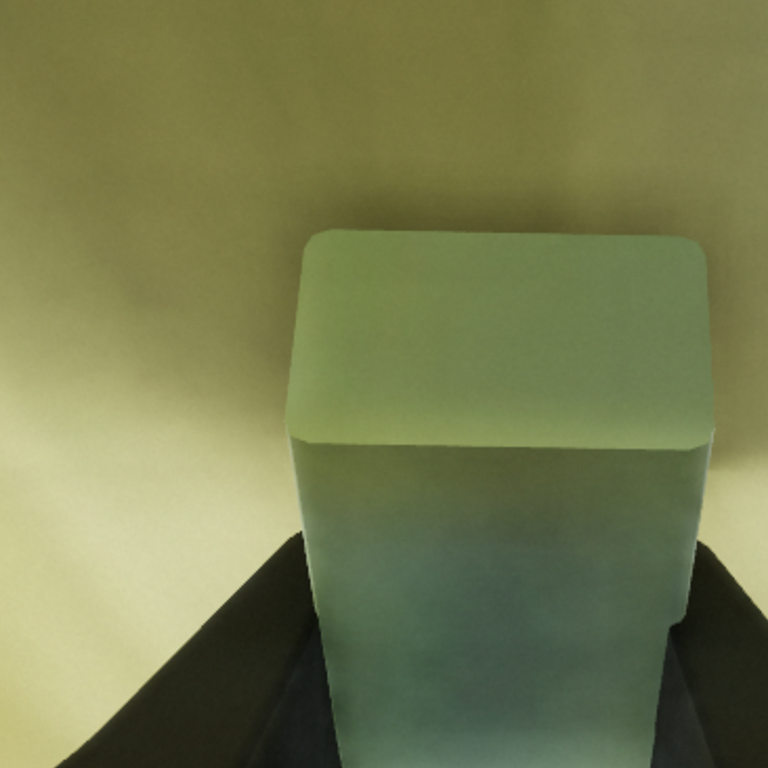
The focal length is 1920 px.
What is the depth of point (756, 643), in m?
0.095
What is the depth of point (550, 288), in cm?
9.0
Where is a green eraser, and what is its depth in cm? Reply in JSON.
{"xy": [529, 412], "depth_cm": 8.5}
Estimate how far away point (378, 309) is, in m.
0.089
